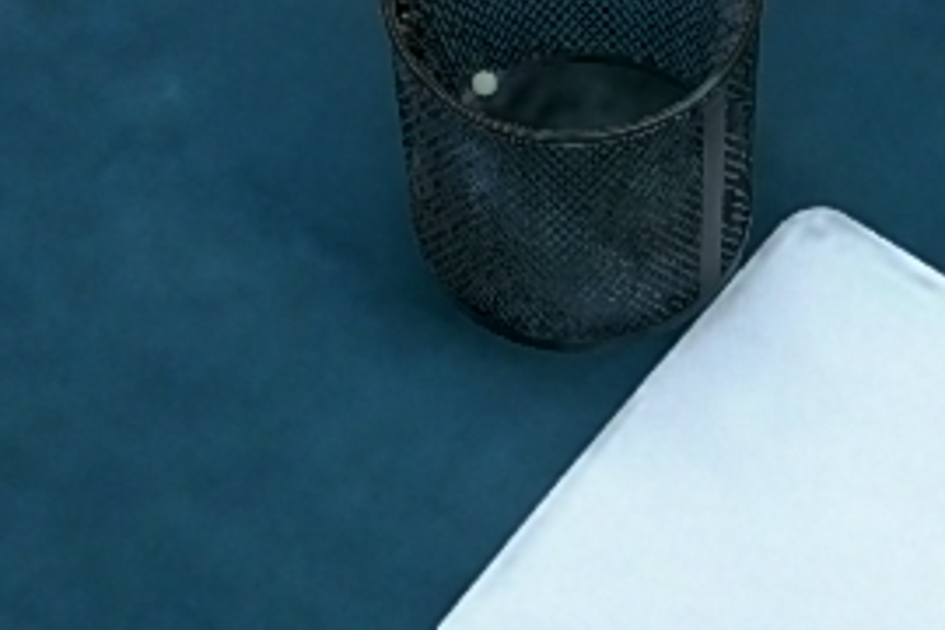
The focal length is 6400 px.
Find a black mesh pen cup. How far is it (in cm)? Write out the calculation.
Location: (586, 215)
Endpoints: (396, 87), (755, 87)
Size in the image = 755 - 396 = 359 px
Actual size ~ 8.3 cm
Depth = focal length * actual size / size in the image = 6400 * 8.3 / 359 = 148.0 cm
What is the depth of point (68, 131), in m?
1.575
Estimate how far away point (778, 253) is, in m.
1.554
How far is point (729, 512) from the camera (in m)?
1.512
